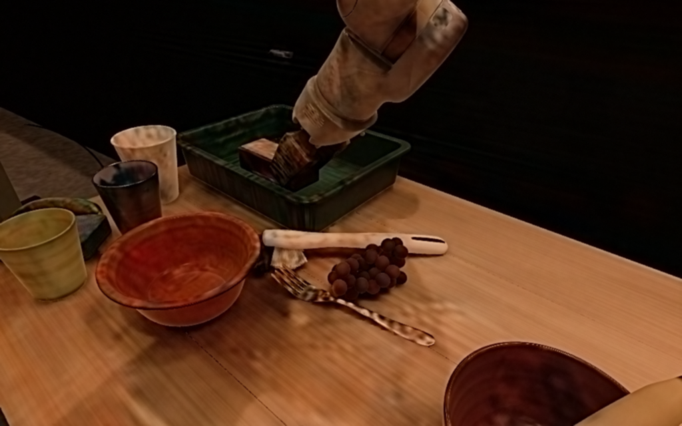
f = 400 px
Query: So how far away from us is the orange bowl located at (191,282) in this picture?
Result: 474 millimetres
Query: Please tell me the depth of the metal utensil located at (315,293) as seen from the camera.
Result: 466 millimetres
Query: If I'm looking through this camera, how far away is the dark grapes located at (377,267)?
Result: 460 millimetres
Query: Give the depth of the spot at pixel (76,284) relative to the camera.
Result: 464 millimetres
